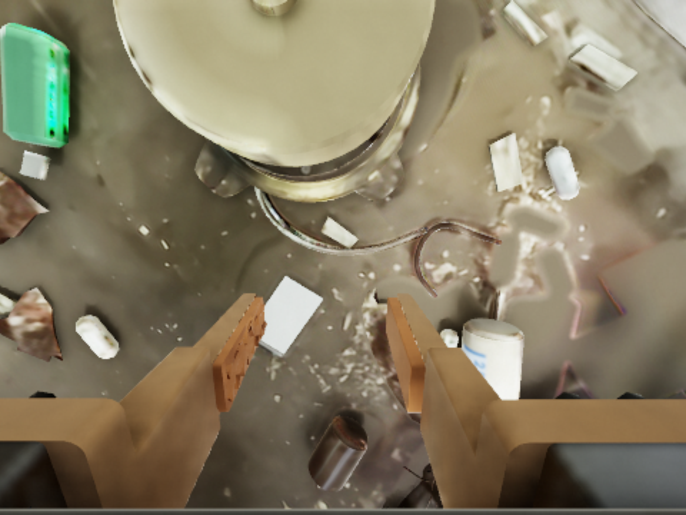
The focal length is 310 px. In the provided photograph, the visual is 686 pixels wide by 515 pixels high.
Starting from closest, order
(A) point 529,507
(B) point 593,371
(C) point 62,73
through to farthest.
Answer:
(A) point 529,507
(C) point 62,73
(B) point 593,371

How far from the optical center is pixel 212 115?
4.04 inches

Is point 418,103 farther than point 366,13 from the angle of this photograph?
Yes

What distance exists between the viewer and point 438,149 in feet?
0.542

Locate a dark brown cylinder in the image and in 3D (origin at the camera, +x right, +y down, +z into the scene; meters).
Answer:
(332, 465), at (-0.006, 0.113, 0.167)

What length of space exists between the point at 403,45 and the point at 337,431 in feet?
0.593

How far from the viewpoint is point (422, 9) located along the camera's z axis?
0.325ft

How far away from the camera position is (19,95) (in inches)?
5.43

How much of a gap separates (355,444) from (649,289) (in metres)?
0.187

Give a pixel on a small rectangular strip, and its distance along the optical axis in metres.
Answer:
(523, 29), 0.154 metres

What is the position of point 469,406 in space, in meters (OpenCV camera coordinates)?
(0.019, 0.023, 0.047)

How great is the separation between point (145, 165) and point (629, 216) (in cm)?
26.5

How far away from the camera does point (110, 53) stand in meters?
0.158

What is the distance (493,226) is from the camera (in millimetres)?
171

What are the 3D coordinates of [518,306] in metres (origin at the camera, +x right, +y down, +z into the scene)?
(0.101, 0.028, 0.178)

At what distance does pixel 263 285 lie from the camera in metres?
0.176

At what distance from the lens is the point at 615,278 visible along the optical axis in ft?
0.575

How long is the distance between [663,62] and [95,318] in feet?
1.060

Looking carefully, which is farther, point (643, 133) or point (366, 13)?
point (643, 133)
